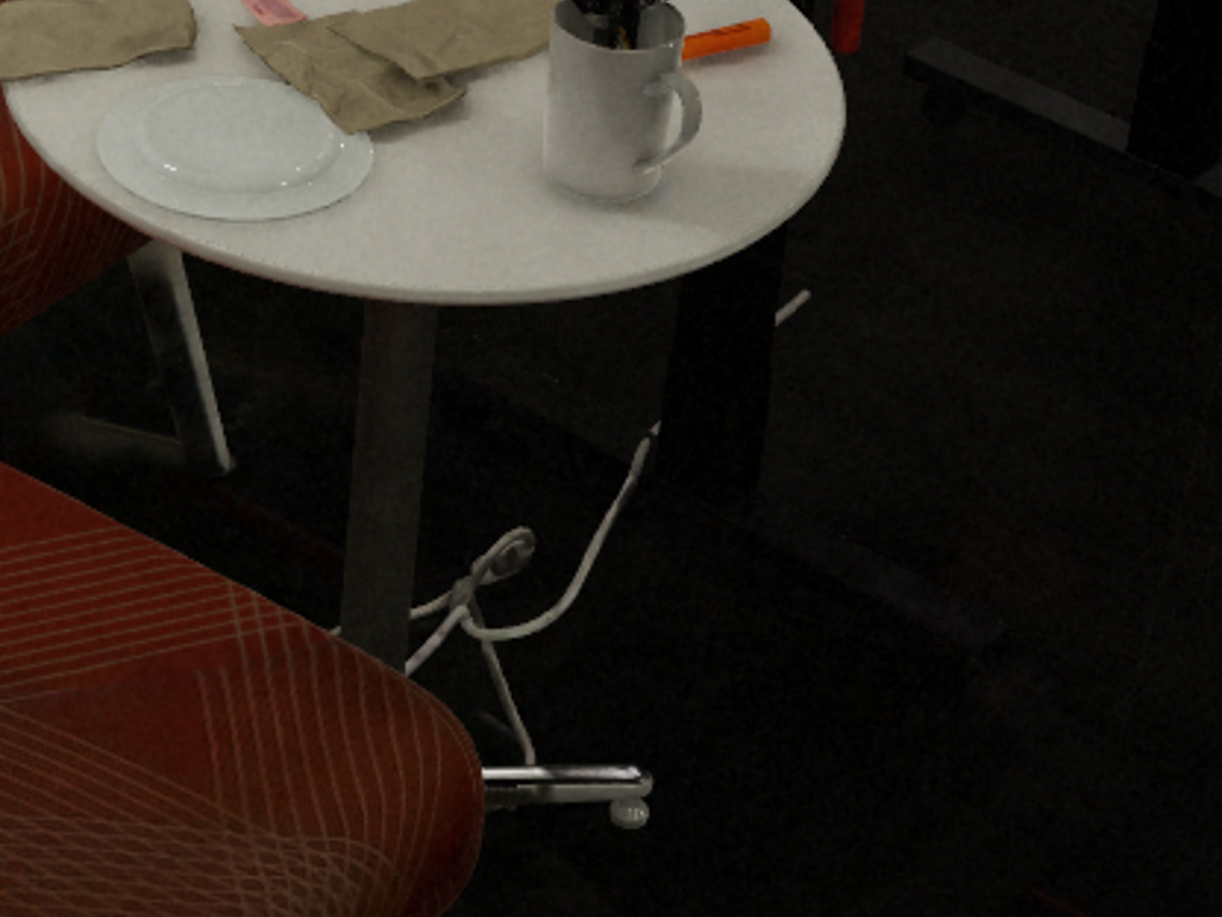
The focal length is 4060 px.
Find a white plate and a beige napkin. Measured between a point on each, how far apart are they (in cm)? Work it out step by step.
White plate: at (218, 160), depth ≈ 274.8 cm
Beige napkin: at (19, 48), depth ≈ 288.2 cm
Offset across the image ≈ 16.5 cm
Depth offset = 288.2 - 274.8 = 13.4 cm
Total distance = √(offset across the image² + depth offset²) = √(16.5² + 13.4²) = 21.3 cm
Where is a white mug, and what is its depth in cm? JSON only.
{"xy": [594, 124], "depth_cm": 272.8}
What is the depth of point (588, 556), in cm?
354.5
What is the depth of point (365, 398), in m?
3.037
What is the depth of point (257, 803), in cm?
261.4
